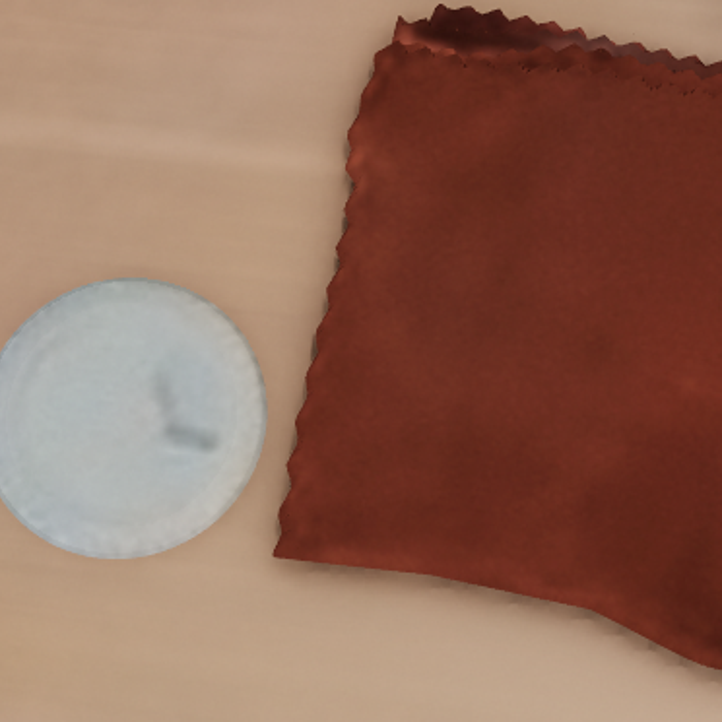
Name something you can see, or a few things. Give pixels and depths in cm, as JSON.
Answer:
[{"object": "round disc", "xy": [173, 424], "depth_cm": 88.0}, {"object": "brown cloth", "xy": [674, 303], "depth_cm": 86.7}]

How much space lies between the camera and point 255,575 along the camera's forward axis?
34.20 inches

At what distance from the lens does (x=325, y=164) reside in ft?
2.948

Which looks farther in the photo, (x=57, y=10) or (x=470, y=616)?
(x=57, y=10)

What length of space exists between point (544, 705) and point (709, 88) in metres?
0.175

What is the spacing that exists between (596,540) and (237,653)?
0.100 metres

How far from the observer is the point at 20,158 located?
91.0cm

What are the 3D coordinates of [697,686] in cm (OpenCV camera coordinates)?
(8.8, 8.5, 84.6)

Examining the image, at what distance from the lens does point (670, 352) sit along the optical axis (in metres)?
0.864

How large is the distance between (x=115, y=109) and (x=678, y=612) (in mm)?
213

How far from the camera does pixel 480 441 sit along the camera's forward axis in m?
0.863

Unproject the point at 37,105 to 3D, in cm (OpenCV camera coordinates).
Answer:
(-9.0, -7.1, 91.4)

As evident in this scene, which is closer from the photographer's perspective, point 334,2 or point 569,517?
point 569,517

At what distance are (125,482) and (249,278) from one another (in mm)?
66

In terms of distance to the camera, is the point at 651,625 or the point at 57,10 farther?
the point at 57,10

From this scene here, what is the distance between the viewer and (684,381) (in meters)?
0.861

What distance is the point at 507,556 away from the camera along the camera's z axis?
2.801 feet

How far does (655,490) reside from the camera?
2.801 ft
